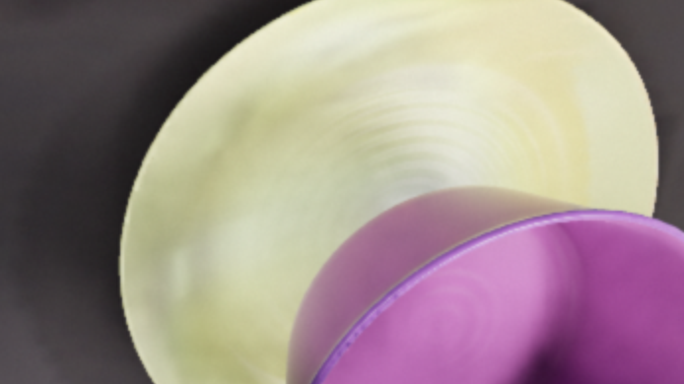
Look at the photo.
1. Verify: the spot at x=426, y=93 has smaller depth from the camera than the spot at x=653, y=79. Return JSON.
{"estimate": true}
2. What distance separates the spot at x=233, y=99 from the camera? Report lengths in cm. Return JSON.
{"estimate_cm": 14.8}
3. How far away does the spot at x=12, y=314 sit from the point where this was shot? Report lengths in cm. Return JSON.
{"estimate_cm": 16.7}
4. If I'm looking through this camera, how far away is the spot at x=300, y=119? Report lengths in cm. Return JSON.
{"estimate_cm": 16.5}
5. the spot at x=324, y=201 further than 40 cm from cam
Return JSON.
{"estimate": false}
